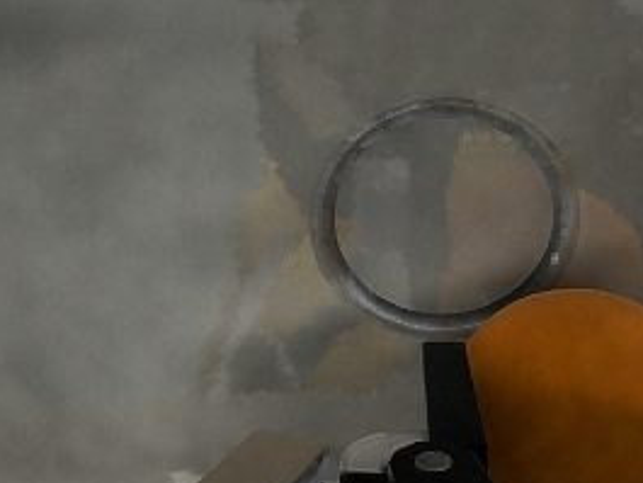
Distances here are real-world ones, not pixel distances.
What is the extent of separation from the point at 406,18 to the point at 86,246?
2.59 inches

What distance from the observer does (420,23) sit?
0.488 ft

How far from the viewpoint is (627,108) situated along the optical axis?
153 mm

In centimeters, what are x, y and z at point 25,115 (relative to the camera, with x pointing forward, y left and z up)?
(15.9, 4.6, 2.0)

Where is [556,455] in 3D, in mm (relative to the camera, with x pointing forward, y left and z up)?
(137, -32, -29)

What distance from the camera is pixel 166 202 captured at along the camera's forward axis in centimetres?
16.5

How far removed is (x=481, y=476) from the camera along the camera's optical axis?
0.375ft

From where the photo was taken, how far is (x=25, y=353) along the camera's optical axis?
0.591 feet

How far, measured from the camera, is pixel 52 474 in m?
0.193

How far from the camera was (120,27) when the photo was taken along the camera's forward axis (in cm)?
15.2

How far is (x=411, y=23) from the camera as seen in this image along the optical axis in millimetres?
149

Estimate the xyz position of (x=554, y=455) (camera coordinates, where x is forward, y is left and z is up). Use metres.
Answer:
(0.137, -0.032, -0.029)

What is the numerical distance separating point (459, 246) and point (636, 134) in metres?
0.034

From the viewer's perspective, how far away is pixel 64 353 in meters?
0.180
